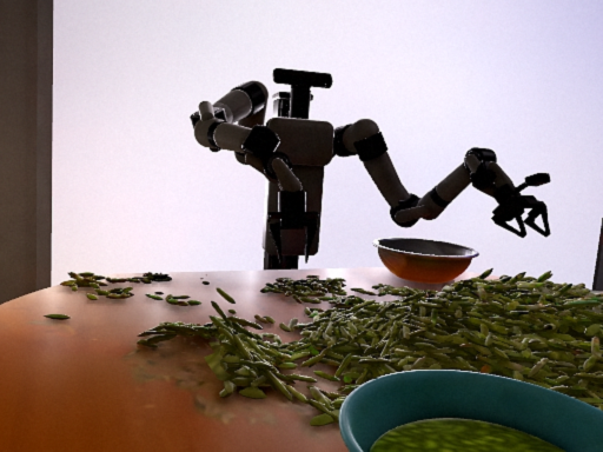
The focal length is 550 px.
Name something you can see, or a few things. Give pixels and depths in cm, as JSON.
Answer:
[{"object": "metal bowl", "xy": [436, 266], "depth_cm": 120.2}, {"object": "green pods", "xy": [116, 292], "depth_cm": 96.8}]

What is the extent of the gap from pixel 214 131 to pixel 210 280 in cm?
33.8

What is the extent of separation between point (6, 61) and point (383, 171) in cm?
172.5

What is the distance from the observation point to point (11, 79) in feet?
7.631

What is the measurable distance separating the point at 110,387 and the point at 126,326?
0.696 ft

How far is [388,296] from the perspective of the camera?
1.115 meters

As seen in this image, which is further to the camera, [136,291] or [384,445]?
[136,291]

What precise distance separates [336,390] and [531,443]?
240 millimetres

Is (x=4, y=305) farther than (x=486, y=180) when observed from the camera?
No

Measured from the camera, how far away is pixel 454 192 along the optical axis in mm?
1495

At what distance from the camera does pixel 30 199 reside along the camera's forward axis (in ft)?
7.954

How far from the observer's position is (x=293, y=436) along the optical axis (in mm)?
544

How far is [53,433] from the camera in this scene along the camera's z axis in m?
0.518

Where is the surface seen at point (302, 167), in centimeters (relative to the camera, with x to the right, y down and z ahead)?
(0.2, -17.4, 164.4)

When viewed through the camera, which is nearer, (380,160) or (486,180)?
(486,180)

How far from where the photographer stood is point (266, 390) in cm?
64.3

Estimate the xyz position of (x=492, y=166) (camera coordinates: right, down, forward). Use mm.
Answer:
(474, -147, 1362)

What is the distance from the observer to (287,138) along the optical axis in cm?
159.1
